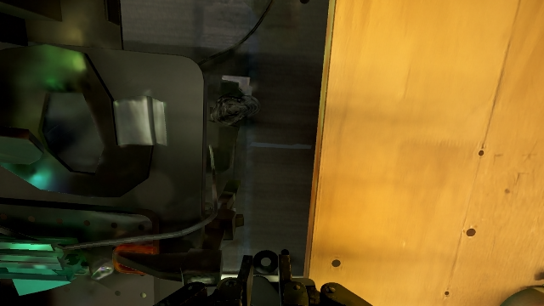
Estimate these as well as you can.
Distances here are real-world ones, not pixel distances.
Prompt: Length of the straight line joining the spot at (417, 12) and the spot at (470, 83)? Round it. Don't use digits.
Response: seven centimetres

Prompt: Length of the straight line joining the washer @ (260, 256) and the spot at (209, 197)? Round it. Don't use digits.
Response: one hundred two centimetres

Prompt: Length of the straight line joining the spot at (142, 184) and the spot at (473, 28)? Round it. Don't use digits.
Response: thirty-two centimetres

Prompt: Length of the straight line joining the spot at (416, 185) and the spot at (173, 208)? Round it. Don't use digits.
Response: twenty-three centimetres

